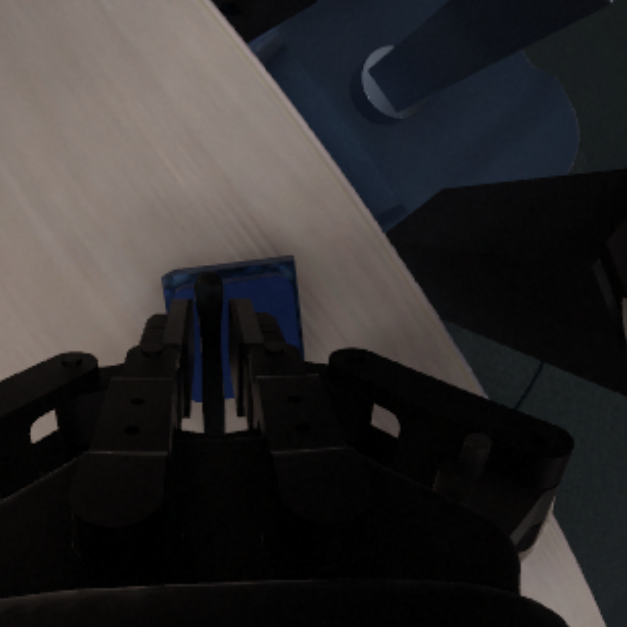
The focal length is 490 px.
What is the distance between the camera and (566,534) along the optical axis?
4.432ft

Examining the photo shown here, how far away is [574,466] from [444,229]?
3.562 ft

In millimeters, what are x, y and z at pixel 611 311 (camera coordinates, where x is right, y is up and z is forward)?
(228, -9, 333)

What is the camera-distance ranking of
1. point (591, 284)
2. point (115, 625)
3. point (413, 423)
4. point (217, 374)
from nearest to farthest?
1. point (115, 625)
2. point (413, 423)
3. point (217, 374)
4. point (591, 284)

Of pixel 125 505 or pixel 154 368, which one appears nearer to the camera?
pixel 125 505

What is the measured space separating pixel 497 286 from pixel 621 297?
171 mm

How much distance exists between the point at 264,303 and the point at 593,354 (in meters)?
0.319

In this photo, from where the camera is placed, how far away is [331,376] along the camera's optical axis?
113 mm

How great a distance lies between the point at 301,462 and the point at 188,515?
0.018 meters

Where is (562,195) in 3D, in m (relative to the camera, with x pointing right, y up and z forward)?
(0.255, 0.106, 0.447)

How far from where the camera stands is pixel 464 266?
529 millimetres

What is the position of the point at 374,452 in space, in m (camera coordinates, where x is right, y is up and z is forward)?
(0.015, -0.033, 0.113)

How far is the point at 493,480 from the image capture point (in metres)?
0.085

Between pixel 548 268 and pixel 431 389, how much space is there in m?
0.326

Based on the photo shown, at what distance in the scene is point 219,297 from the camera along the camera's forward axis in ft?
0.500

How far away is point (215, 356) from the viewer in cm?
15.8

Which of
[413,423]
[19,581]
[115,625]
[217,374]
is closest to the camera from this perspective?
[115,625]

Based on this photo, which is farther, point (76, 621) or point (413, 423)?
point (413, 423)

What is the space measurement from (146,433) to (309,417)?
0.087ft

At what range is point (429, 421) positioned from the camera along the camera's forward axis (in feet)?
0.312

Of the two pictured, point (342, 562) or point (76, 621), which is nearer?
point (76, 621)

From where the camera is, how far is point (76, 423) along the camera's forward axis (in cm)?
10.1

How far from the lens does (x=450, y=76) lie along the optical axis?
0.516 meters
